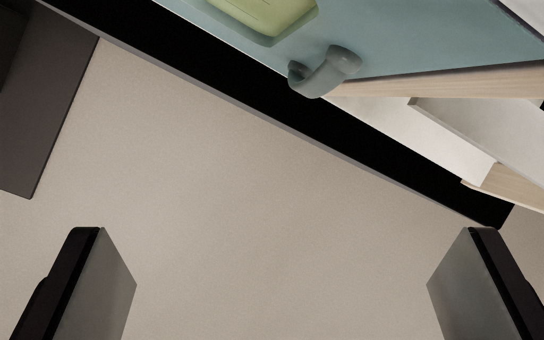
Question: How far should I advance the hand so its fingertips are level with the point at x=532, y=139? Reply in plain English.
Answer: Looks like 8.9 cm.

Question: How far ahead, along the approach direction, is the point at x=95, y=27 from the gripper fingers? Reply in plain English.
Answer: 25.7 cm forward.

Question: how far r the fingers from the point at x=485, y=21
Reply in plain English.
Answer: Close to 7.8 cm.

Question: Compared with the jaws, is the point at x=532, y=139 on the left or the right? Reply in plain English.
Answer: Hmm, right.

